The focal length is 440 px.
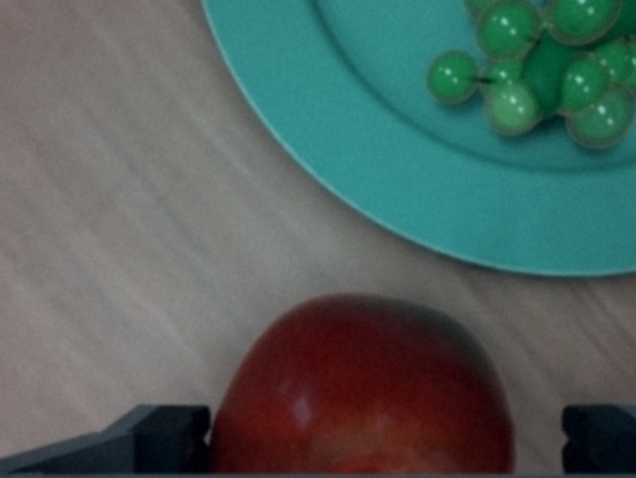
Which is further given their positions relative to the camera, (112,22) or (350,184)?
(112,22)

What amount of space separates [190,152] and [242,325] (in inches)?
2.43

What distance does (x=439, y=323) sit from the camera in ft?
0.313

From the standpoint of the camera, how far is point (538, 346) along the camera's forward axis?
0.473 ft

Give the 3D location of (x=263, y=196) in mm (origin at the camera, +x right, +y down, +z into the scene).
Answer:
(-18, -14, 152)

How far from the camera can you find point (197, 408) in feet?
0.309

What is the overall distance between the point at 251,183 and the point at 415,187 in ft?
0.183

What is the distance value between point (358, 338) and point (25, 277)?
0.128 meters

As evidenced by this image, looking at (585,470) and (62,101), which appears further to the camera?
(62,101)

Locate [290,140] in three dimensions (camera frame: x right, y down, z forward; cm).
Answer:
(-0.8, -3.1, 13.8)

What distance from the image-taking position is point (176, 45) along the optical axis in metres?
0.156

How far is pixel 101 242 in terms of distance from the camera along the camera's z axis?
6.11 inches

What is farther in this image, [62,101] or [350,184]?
[62,101]

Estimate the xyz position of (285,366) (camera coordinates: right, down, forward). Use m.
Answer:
(-0.006, 0.023, 0.082)

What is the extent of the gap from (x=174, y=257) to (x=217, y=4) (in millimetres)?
83

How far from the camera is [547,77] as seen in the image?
12.1cm

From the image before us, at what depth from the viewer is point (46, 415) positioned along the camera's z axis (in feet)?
0.507

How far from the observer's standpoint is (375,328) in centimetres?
8.6

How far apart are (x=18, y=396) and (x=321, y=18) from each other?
0.526 ft

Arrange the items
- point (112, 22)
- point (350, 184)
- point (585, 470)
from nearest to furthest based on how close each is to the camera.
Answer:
point (585, 470) → point (350, 184) → point (112, 22)

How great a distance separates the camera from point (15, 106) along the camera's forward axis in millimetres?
159

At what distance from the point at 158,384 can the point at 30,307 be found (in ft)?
0.164

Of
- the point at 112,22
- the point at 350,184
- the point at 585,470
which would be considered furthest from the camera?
the point at 112,22
